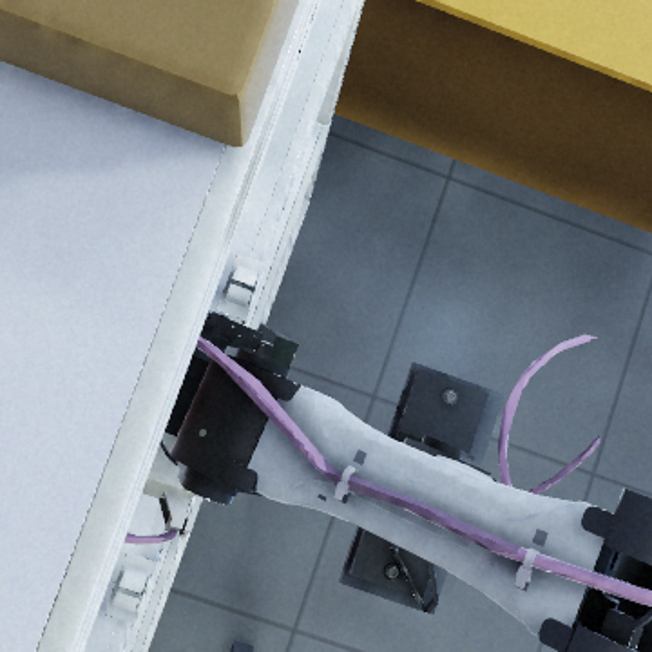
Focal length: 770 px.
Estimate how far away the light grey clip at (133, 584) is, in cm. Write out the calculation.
True size ≈ 6.0 cm
Edge pixels: (120, 619), (143, 558)
Apparent size = √((143 - 120)² + (619 - 558)²) = 65 px
Depth = focal length × true size / apparent size = 770 × 6.0 / 65 = 71.1 cm
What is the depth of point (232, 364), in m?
0.420
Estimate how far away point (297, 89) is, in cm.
77.9
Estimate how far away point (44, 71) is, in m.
0.320
